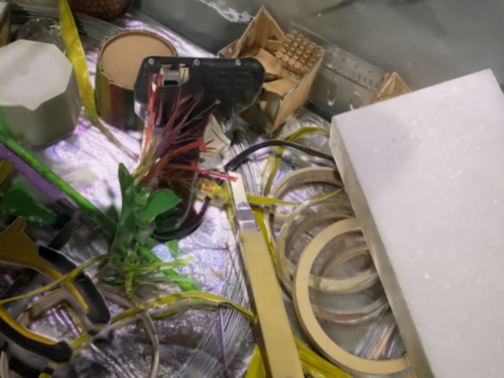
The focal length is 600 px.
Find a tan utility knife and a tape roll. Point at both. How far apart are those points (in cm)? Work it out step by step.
Tan utility knife: pixel (274, 342), depth ≈ 35.1 cm
Tape roll: pixel (296, 174), depth ≈ 41.5 cm
Difference in the image plane ≈ 10.1 cm
Depth difference = 41.5 − 35.1 = 6.4 cm
Straight-line distance = √(difference in the image plane² + depth difference²) = √(10.1² + 6.4²) = 12.0 cm
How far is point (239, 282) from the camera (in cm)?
37.6
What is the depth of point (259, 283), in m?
0.366
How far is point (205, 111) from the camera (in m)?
0.370
